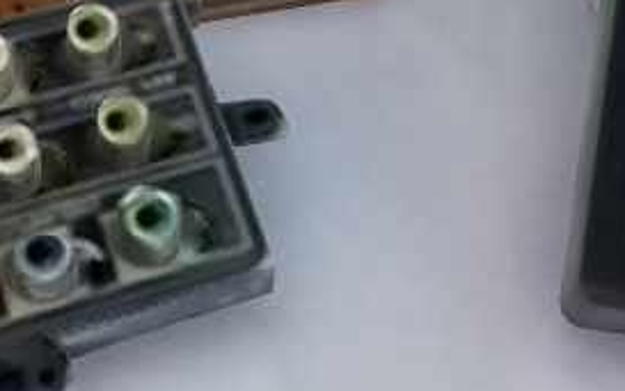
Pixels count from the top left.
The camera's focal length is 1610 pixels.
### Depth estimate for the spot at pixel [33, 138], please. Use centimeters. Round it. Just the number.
22

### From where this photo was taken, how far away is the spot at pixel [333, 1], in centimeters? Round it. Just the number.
29

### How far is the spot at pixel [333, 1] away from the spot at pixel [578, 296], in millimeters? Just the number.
88

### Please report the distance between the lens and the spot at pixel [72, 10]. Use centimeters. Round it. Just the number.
24

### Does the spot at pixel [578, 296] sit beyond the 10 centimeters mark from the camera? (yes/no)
yes

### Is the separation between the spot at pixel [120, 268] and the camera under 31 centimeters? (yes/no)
yes

